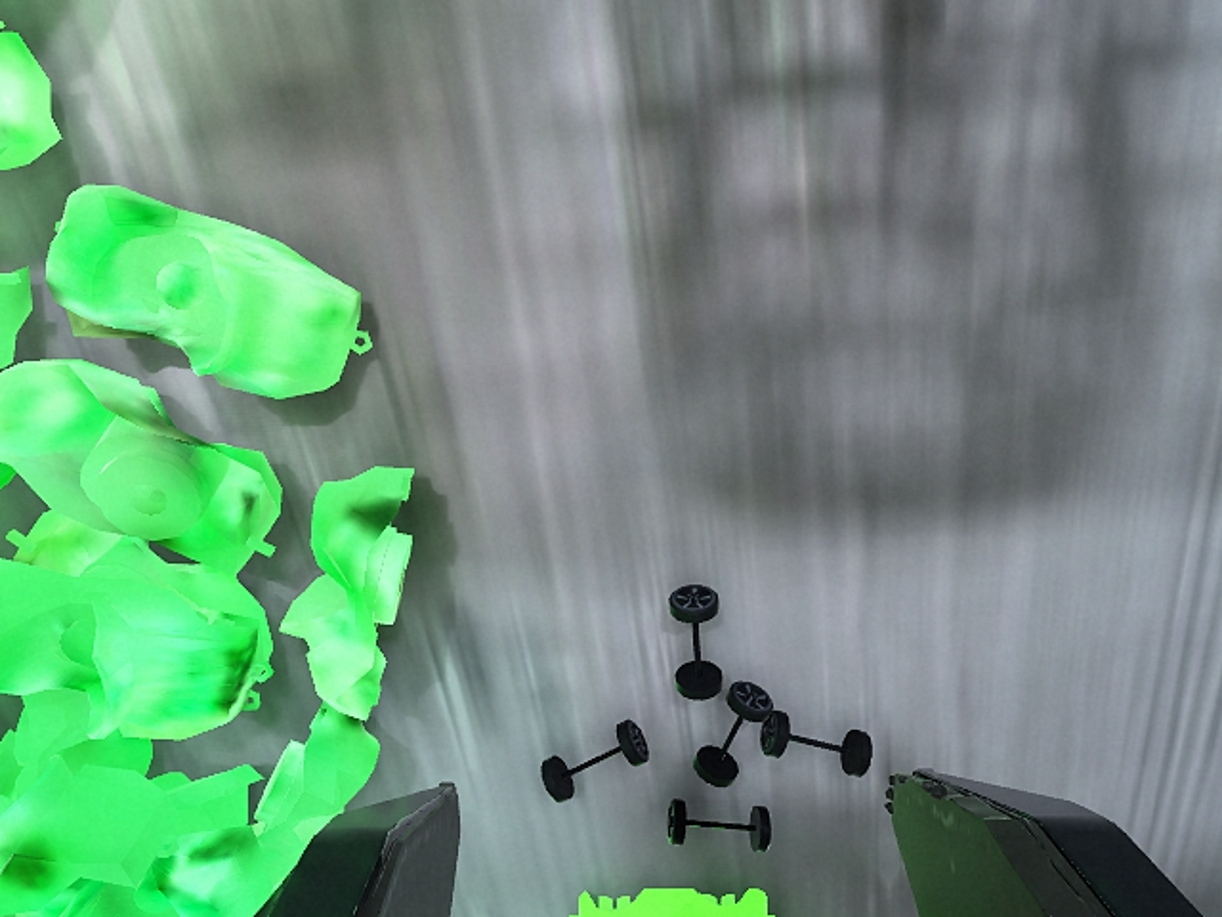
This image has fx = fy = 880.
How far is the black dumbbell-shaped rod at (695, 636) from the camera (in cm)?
22.6
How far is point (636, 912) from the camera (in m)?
0.262
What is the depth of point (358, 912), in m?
0.065
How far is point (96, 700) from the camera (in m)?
0.188
